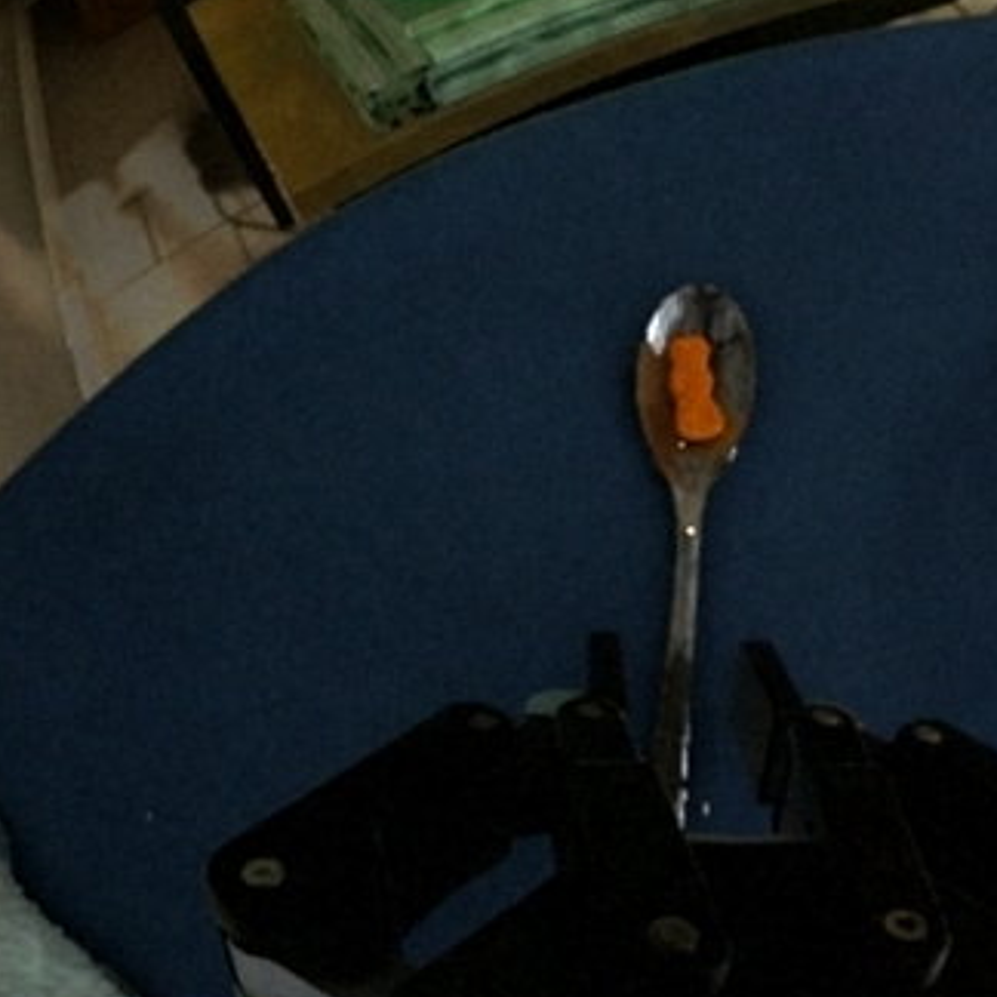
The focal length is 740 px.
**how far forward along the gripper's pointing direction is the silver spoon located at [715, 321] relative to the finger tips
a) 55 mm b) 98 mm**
a) 55 mm

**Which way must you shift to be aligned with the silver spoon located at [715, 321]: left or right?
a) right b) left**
a) right

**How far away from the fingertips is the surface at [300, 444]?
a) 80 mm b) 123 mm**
b) 123 mm

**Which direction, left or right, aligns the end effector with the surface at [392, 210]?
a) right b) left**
b) left

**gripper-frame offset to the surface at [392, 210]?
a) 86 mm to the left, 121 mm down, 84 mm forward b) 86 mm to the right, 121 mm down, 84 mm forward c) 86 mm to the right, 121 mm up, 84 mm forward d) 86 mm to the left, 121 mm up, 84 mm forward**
d) 86 mm to the left, 121 mm up, 84 mm forward

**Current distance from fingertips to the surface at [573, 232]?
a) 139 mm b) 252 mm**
a) 139 mm

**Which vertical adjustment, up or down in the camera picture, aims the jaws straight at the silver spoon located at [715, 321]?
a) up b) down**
a) up

